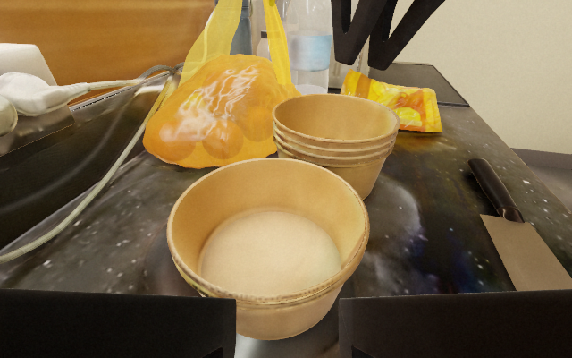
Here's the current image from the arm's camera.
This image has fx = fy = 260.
What's the range from the camera to the white plug at pixel (x=25, y=89) in cm? Just the number.
20.1
In terms of distance from the camera, does the paper bowl at pixel (x=237, y=237) exceed the spot at pixel (x=244, y=275)?
Yes
Estimate the distance from the camera to the power cord at pixel (x=113, y=84). Measure in cm. Just the number.
27.2
How much extra distance from the camera does the spot at pixel (x=460, y=66) have compared with the spot at pixel (x=112, y=9) in cm? Just the number.
123.6
